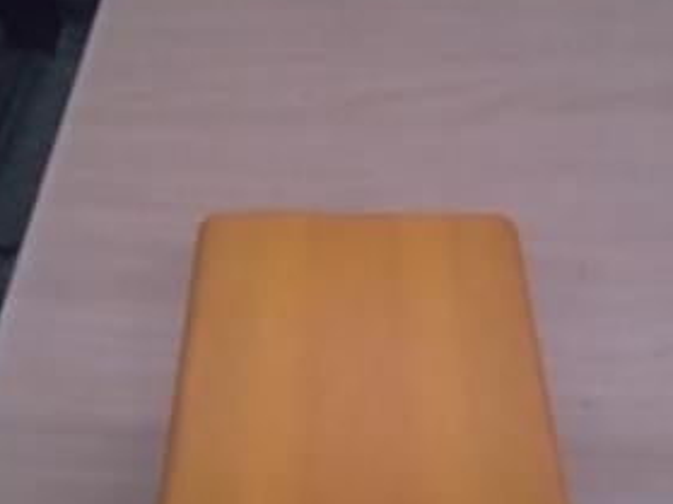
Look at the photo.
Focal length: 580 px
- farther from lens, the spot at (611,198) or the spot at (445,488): spot at (611,198)
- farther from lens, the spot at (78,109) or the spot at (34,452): spot at (78,109)
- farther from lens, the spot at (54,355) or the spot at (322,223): spot at (54,355)
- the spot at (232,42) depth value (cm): 29.5
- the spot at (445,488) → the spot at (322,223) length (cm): 5.7
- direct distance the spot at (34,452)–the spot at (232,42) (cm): 20.9
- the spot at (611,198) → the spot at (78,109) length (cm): 24.6
